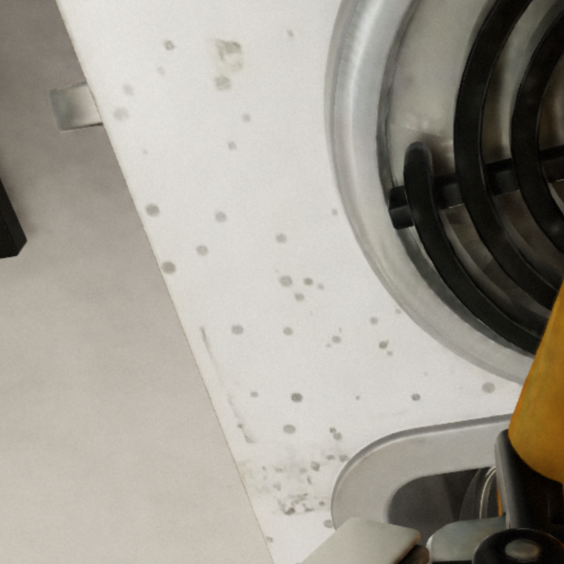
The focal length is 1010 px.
Does the camera see the surface at (112, 346) from a shorter distance than the surface at (176, 81)? True or false? Answer: false
Which lies at a shorter distance from the camera: the surface at (215, 345) or the surface at (410, 41)? Tell me briefly. Answer: That would be the surface at (410, 41).
How far is it from the surface at (410, 41) over to the surface at (438, 38)? Answer in inches. Tell me briefly. Answer: Close to 0.2 in.
I'd like the distance from the camera to the surface at (328, 415). Answer in inches. Tell me briefly. Answer: Looks like 10.0 in.
Checking: how far is the surface at (438, 38) from my camera right now? Answer in inches. Tell me briefly. Answer: About 7.7 in.
